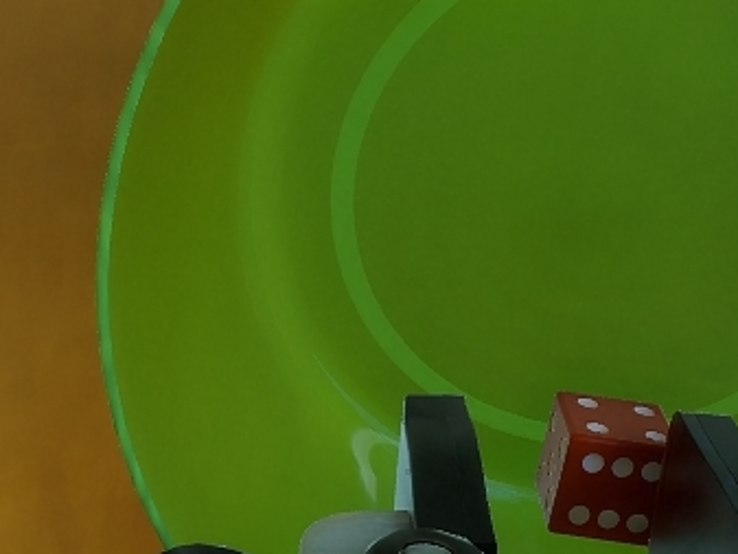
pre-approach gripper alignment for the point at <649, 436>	right: 13 millimeters, up: 2 millimeters
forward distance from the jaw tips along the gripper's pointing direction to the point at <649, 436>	6 millimeters
